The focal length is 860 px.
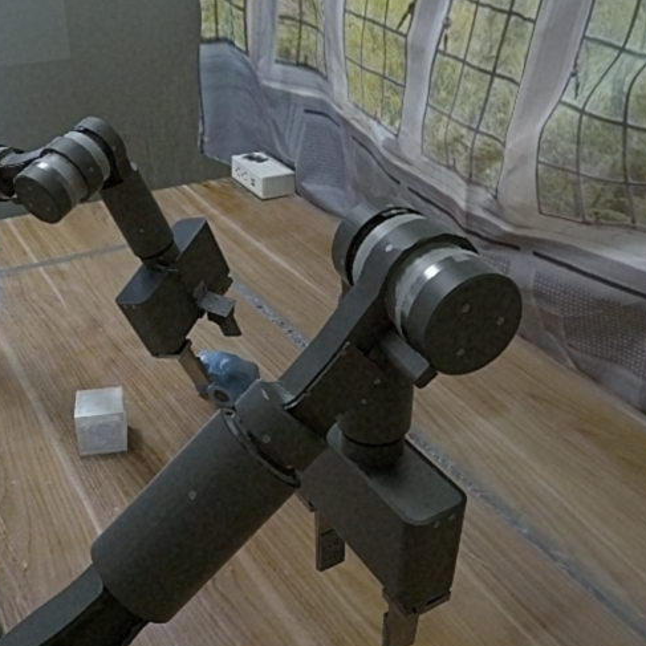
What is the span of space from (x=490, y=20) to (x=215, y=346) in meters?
0.535

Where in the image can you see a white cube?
(105, 415)

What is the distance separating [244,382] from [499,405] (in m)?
0.308

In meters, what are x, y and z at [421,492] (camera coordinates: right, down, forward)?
(0.059, 0.102, 0.521)

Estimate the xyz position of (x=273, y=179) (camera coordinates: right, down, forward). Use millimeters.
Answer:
(-92, -268, 1591)

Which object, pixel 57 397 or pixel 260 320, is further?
pixel 260 320

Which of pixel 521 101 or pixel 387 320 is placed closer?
pixel 387 320

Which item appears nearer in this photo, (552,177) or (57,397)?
(552,177)

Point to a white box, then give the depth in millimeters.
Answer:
(259,170), 1610 millimeters

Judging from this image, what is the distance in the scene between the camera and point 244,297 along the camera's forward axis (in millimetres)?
1269

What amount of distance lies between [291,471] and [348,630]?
1.151 feet

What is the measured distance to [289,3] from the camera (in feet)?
4.857

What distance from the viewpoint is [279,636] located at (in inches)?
29.11

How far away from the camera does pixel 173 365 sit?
1105 millimetres

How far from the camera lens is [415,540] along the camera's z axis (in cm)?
50.5

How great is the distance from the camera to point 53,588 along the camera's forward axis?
0.777m

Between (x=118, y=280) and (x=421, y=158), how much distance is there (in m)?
0.495

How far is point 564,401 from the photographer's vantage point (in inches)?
41.53

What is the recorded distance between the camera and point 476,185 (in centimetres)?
109.7
